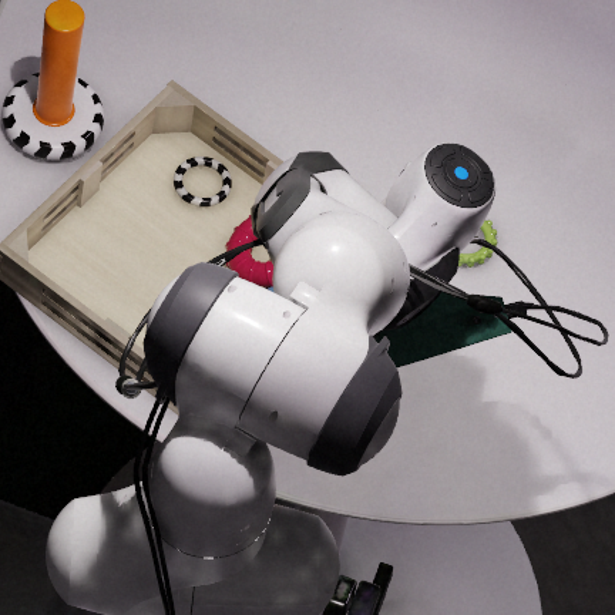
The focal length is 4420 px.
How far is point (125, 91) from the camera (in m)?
4.618
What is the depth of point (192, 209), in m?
4.542
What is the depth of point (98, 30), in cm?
465.7
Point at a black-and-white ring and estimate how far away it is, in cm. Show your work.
Location: (194, 200)
Opposite edges: (173, 182), (232, 182)
Apparent span = 232 - 173 = 59 px
Real span ≈ 6.0 cm
Depth = focal length × real span / apparent span = 4420 × 6.0 / 59 = 449.5 cm
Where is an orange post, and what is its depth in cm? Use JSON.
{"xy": [56, 107], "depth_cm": 453.4}
